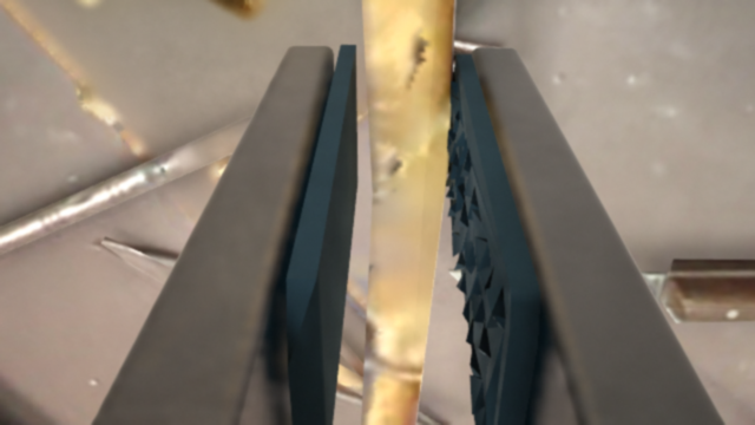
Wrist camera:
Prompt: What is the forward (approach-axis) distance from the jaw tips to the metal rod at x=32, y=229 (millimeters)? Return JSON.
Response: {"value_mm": 49}

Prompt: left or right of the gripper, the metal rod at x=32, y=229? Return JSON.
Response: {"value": "left"}

